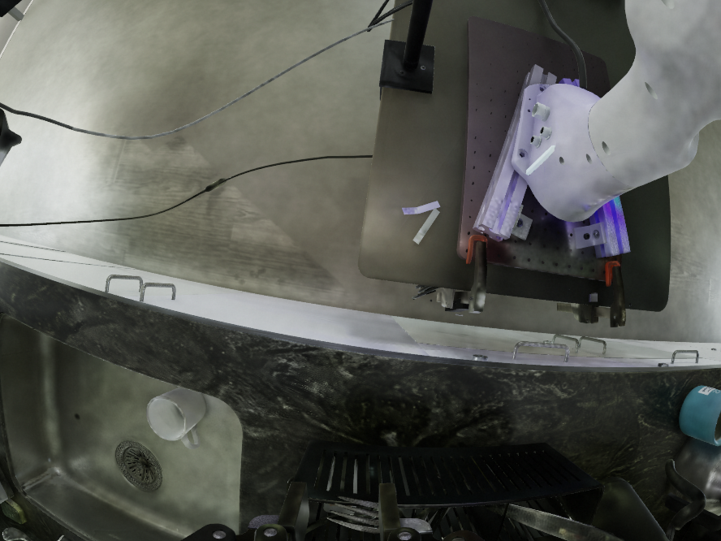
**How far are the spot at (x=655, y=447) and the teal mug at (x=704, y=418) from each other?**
3.7 in

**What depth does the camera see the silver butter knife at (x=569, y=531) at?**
6.4 in

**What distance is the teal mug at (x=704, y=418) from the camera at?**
11.8 in

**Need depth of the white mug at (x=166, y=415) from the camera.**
18.6 in

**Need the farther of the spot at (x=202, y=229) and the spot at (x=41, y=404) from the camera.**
the spot at (x=202, y=229)

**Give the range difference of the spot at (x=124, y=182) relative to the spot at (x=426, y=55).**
30.1 in

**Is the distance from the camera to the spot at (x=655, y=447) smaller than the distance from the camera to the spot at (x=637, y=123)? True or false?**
false

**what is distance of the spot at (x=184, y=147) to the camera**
49.9 in

